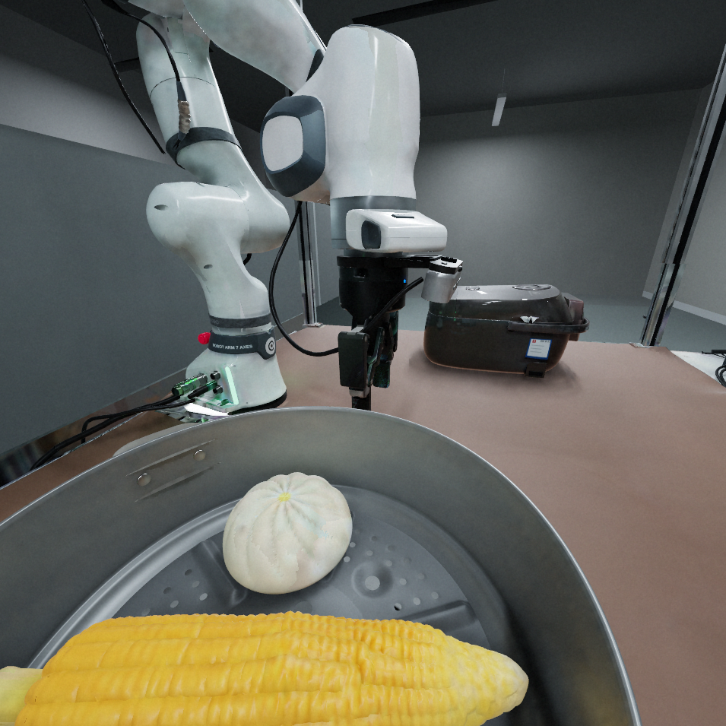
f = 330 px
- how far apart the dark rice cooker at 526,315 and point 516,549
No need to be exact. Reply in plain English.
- Roughly 67 cm.
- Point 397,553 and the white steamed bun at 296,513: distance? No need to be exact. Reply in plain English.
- About 8 cm, straight-line.
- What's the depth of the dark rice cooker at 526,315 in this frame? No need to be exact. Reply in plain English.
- That's 73 cm.
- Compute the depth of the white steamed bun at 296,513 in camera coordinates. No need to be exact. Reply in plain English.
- I'd say 19 cm.
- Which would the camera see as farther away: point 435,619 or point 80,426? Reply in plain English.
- Point 80,426, it's more distant.
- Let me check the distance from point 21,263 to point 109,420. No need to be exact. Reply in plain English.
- Estimated: 70 cm.
